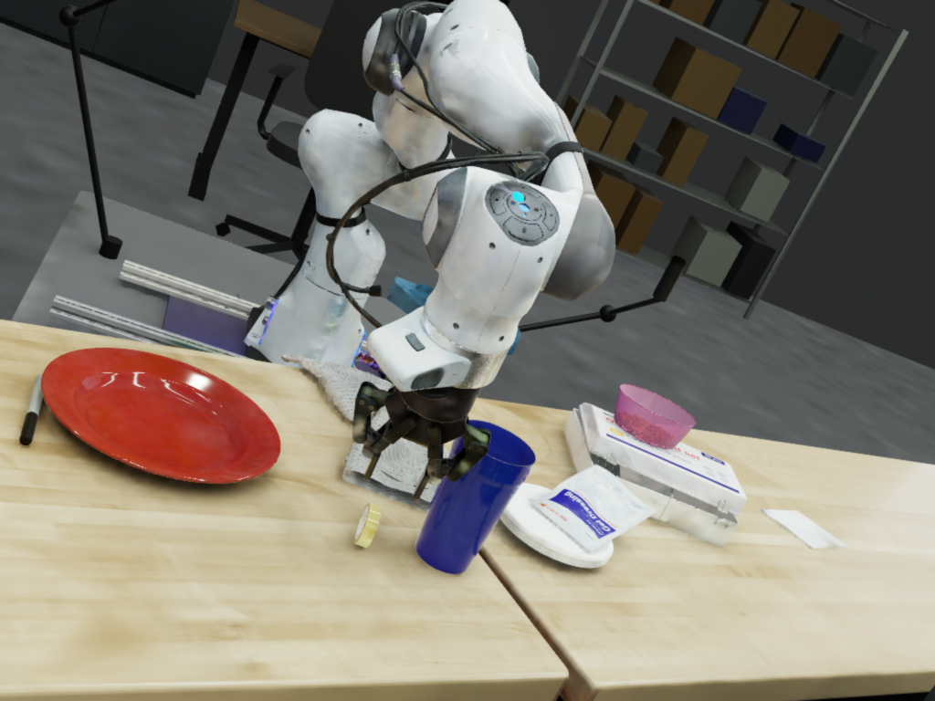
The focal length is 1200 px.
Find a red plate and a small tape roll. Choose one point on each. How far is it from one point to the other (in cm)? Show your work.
Red plate: pixel (120, 411), depth ~ 128.2 cm
Small tape roll: pixel (362, 534), depth ~ 122.8 cm
Offset across the image ~ 29.2 cm
Depth offset = 128.2 - 122.8 = 5.4 cm
Distance = sqrt(offset across the image**2 + depth offset**2) = sqrt(29.2**2 + 5.4**2) = 29.7 cm
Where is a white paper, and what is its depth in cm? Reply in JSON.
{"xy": [800, 522], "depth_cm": 187.2}
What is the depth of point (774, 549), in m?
1.74
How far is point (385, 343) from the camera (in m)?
1.06
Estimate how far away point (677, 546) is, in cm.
159.8
